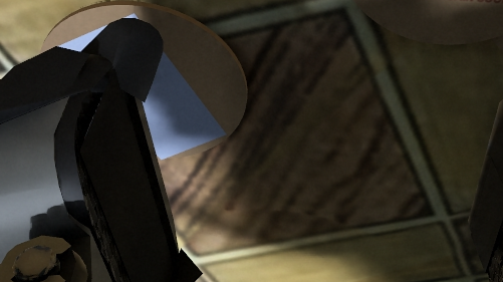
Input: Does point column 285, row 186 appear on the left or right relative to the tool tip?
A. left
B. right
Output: A. left
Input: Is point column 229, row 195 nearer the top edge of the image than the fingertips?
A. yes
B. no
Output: B. no
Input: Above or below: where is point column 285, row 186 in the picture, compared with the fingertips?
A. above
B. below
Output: B. below
